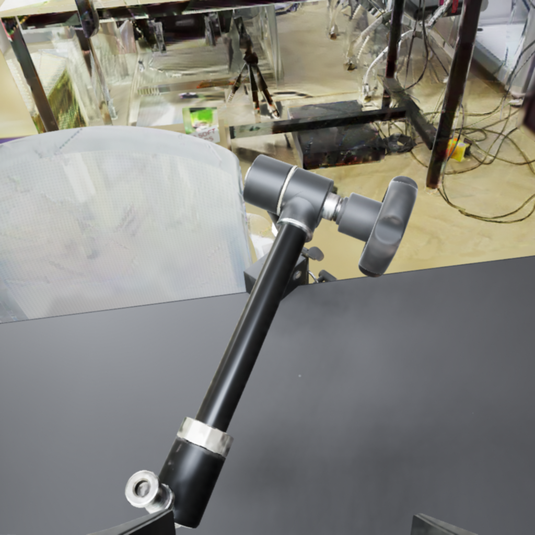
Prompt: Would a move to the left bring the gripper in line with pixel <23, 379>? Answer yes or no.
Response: Yes.

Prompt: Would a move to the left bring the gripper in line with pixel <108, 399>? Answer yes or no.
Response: Yes.

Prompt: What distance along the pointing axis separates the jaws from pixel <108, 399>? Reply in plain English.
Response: Along the tool axis, pixel <108, 399> sits beyond the tool tip by 28.3 centimeters.

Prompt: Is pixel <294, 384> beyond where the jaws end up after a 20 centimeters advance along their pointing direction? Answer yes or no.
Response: Yes.

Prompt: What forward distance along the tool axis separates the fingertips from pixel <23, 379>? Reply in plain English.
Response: For the fingertips to be even with pixel <23, 379>, the arm must advance 30.7 centimeters.

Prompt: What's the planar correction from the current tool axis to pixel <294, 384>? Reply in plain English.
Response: To center pixel <294, 384> on the tool axis, the gripper moves 0.9 centimeters right and 16.3 centimeters down.

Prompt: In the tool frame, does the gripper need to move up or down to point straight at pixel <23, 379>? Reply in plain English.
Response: For pointing at pixel <23, 379>, the required vertical shift in the gripper's own frame is down.

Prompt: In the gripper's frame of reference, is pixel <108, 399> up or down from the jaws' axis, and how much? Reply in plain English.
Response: For the arm to point straight at pixel <108, 399>, its up/down shift in the gripper's frame is 17.7 centimeters down.

